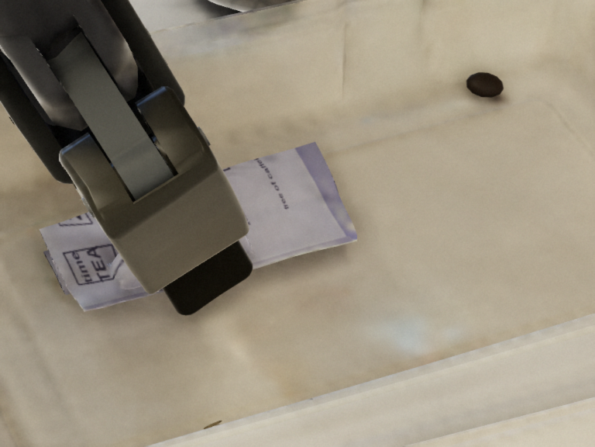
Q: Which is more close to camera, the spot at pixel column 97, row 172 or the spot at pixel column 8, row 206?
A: spot at pixel column 97, row 172
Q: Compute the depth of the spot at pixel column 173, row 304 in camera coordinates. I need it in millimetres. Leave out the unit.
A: 530
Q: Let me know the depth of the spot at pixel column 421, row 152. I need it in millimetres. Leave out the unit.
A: 593
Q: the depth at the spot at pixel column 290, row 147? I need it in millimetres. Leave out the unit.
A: 592
